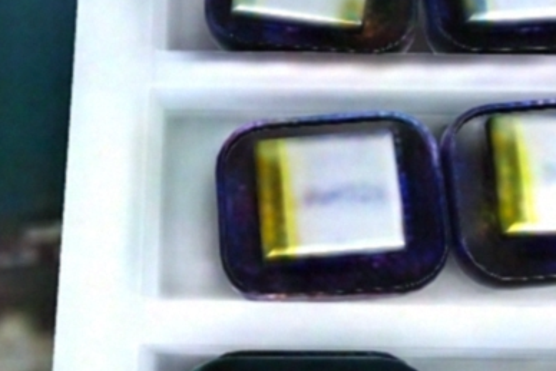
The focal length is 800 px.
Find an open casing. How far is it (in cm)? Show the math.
Pixel: (350, 195)
Opposite edges: (216, 217), (445, 199)
Size in pixels = √((445 − 216)² + (217 − 199)²) = 230 px
True size ≈ 4.7 cm
Depth = focal length × true size / size in pixels = 800 × 4.7 / 230 = 16.3 cm
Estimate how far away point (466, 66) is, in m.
0.170
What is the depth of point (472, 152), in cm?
16.8
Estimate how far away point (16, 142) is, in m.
0.190
